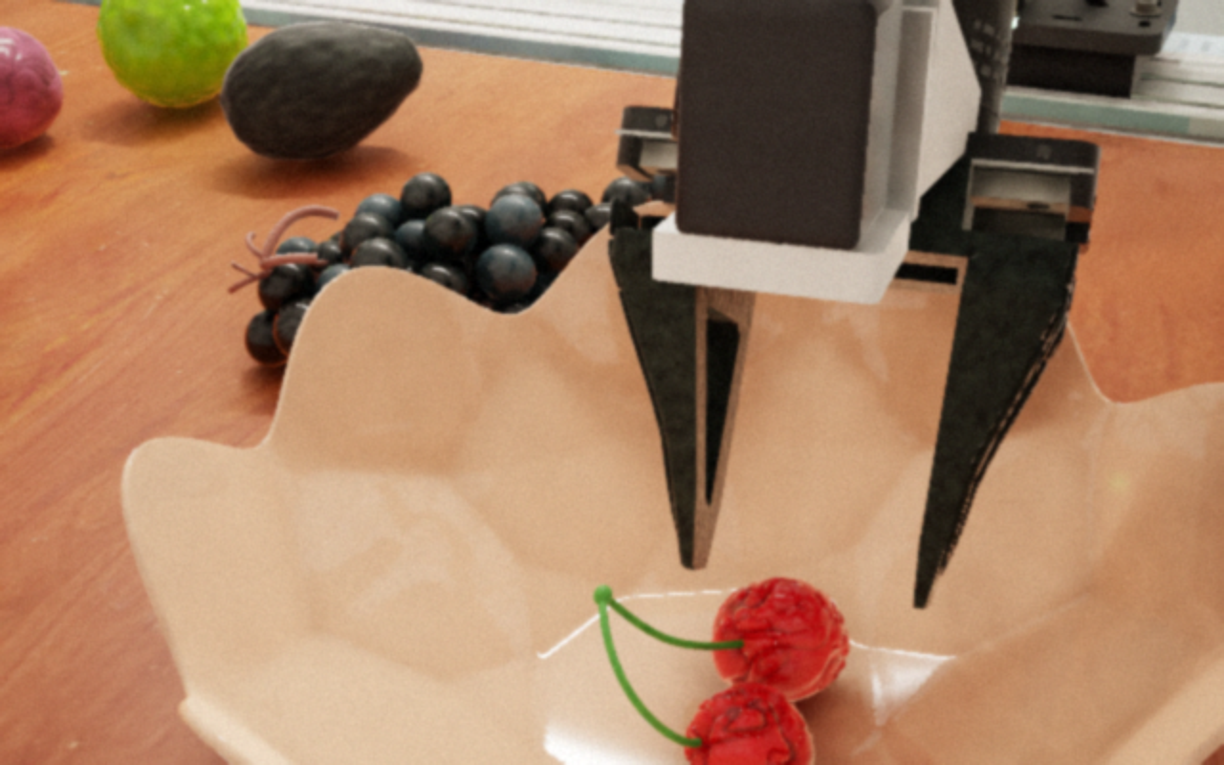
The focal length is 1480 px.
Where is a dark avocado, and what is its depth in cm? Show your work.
Position in the image: (291, 108)
Edge pixels: (221, 90), (415, 90)
Size in the image = 415 - 221 = 194 px
Physical size ~ 8.4 cm
Distance from the camera = focal length * physical size / size in the image = 1480 * 8.4 / 194 = 64.1 cm
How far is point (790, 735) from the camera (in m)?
0.312
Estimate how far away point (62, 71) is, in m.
0.803
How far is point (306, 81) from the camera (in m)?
0.636
